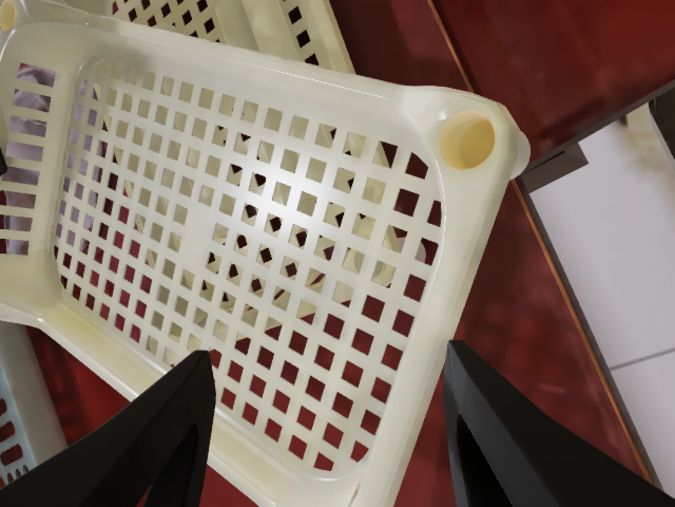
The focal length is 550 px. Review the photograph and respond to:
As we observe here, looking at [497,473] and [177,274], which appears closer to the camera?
[497,473]

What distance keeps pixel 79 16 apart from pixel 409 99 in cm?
21.0

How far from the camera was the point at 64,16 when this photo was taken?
0.293m

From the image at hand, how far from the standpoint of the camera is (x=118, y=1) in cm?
39.3

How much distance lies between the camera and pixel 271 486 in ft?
0.795

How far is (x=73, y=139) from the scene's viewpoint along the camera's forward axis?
0.439 meters

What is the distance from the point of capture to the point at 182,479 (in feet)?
0.328

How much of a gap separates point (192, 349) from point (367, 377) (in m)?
0.141

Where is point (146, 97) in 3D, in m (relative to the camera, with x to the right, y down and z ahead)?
(-0.103, -0.084, 0.296)

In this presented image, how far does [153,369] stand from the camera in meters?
0.300

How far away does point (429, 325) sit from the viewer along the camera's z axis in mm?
168

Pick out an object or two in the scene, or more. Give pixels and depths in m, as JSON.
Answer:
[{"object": "cream basket", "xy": [471, 176], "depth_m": 0.159}]

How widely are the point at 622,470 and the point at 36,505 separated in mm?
68

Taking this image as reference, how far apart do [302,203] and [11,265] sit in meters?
0.189

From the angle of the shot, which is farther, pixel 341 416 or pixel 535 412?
pixel 341 416

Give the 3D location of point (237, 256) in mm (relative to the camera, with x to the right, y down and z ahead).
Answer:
(-48, 1, 263)

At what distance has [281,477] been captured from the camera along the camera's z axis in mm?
246

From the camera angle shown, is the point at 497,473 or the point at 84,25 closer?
the point at 497,473
